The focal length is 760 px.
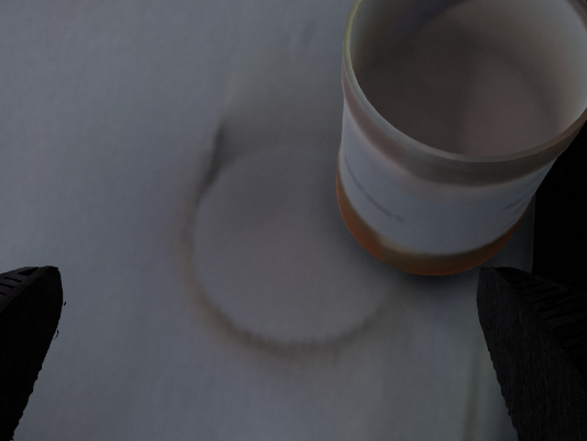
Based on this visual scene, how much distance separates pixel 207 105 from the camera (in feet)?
0.909

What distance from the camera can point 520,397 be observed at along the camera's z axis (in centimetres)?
12.9

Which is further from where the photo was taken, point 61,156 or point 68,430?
point 61,156

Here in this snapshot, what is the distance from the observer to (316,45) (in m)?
0.285

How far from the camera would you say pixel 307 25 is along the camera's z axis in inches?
11.37

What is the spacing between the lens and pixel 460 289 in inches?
9.77

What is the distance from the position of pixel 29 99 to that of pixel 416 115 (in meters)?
0.148

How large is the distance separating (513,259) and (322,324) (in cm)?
6.7

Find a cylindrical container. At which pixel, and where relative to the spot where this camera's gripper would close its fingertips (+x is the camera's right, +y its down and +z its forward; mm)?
(419, 90), offset (41, -44, 52)

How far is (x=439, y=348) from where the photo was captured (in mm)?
241

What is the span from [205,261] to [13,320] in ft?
0.410

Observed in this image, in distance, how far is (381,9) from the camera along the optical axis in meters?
0.200

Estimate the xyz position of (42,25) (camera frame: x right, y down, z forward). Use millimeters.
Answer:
(-97, -75, 293)

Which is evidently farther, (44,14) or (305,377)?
(44,14)

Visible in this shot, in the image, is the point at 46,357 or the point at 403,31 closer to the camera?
the point at 403,31

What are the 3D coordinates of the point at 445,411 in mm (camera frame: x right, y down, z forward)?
(47, 59, 234)

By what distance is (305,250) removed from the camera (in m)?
0.255

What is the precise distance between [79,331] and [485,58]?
153 millimetres
